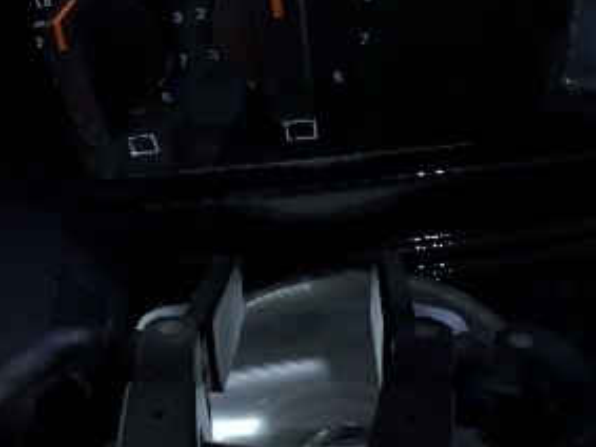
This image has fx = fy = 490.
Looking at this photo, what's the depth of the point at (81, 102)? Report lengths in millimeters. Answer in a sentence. The range from the camera to the point at (81, 102) is 151 mm.
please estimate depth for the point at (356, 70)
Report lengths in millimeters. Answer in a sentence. The point at (356, 70) lies at roughly 183 mm from the camera.
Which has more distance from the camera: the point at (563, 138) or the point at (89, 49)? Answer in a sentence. Looking at the point at (89, 49) and the point at (563, 138), the one further back is the point at (563, 138).
